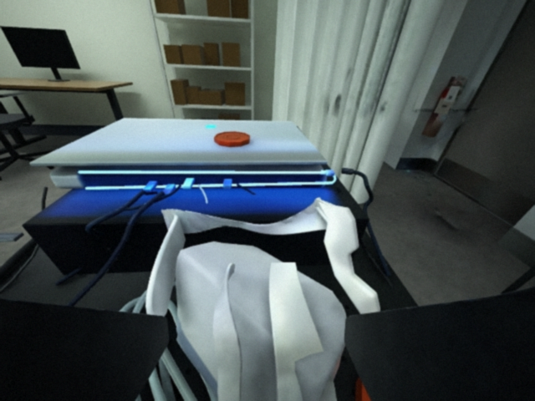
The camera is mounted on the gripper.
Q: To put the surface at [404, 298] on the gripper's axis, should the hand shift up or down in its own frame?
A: To aim directly at the surface at [404, 298], the end effector must shift, in its own frame, down.
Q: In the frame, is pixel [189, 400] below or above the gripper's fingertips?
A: Pixel [189, 400] appears below the gripper's fingertips in the frame.
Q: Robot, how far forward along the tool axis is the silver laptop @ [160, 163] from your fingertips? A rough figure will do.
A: Around 21 cm forward.
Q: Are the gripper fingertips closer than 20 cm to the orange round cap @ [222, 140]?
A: No
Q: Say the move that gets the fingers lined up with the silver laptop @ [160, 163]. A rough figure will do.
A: 14 cm to the left and 7 cm up, then it's aligned.
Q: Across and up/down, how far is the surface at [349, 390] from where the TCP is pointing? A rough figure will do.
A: The move is 8 cm to the right and 14 cm down.
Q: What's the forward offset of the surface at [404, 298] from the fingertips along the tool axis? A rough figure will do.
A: That'd be 18 cm.
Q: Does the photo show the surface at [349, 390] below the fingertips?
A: Yes.
